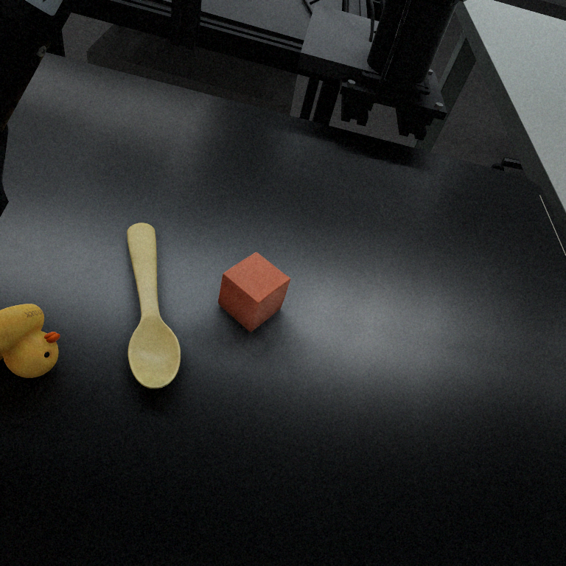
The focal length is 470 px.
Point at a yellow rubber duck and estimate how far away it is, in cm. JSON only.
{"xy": [20, 348], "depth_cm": 26.3}
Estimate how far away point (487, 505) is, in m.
0.287
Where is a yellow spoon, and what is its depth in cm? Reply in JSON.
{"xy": [152, 334], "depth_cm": 31.2}
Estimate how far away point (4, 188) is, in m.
0.383
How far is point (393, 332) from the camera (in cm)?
36.5
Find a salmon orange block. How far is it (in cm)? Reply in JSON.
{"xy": [261, 290], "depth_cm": 31.9}
